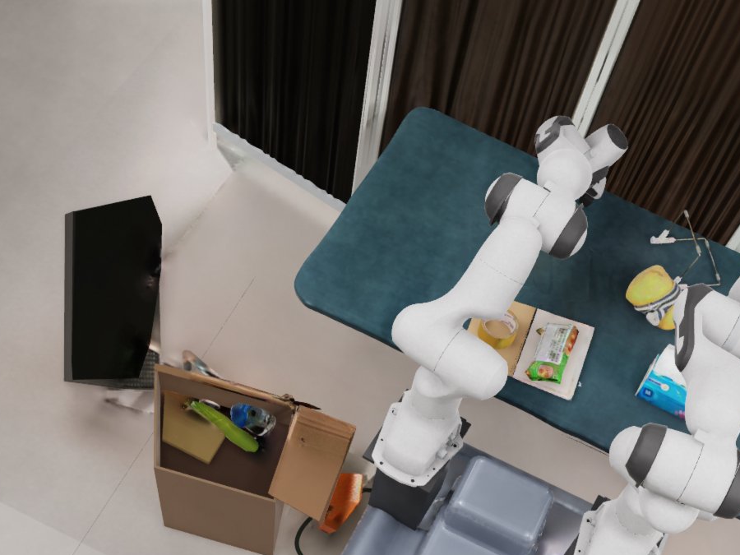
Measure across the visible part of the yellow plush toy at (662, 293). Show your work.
Physical size ≈ 11.0 cm
Edge pixels: (643, 313), (675, 281)
Size in pixels = √((675 − 643)² + (313 − 281)²) = 45 px
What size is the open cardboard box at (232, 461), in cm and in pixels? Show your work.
Physical size ≈ 50.0 cm
Edge pixels: (153, 439), (333, 491)
Size in pixels = √((333 − 153)² + (491 − 439)²) = 187 px
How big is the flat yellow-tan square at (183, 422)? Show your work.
Physical size ≈ 17.6 cm
Edge pixels: (163, 412), (221, 442)
Size in pixels = √((221 − 163)² + (442 − 412)²) = 65 px
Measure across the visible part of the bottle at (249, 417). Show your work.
Physical size ≈ 12.1 cm
Edge pixels: (231, 409), (273, 427)
Size in pixels = √((273 − 231)² + (427 − 409)²) = 46 px
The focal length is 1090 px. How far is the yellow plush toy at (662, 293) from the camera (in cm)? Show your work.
Depth = focal length × physical size ÷ size in pixels = 1090 × 11.0 ÷ 45 = 266.4 cm
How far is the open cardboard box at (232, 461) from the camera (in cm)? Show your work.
Depth = focal length × physical size ÷ size in pixels = 1090 × 50.0 ÷ 187 = 291.4 cm
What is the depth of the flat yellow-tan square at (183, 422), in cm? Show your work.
Depth = focal length × physical size ÷ size in pixels = 1090 × 17.6 ÷ 65 = 295.1 cm
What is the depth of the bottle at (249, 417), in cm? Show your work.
Depth = focal length × physical size ÷ size in pixels = 1090 × 12.1 ÷ 46 = 286.7 cm
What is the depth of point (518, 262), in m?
2.10
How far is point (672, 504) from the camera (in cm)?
184.1
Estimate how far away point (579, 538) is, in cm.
239.8
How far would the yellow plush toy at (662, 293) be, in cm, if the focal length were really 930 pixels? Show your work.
Depth = focal length × physical size ÷ size in pixels = 930 × 11.0 ÷ 45 = 227.3 cm
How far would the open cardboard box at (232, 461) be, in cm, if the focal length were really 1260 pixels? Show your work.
Depth = focal length × physical size ÷ size in pixels = 1260 × 50.0 ÷ 187 = 336.9 cm
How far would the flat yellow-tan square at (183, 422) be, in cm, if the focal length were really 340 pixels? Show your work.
Depth = focal length × physical size ÷ size in pixels = 340 × 17.6 ÷ 65 = 92.1 cm
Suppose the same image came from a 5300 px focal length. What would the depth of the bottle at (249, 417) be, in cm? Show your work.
Depth = focal length × physical size ÷ size in pixels = 5300 × 12.1 ÷ 46 = 1394.1 cm
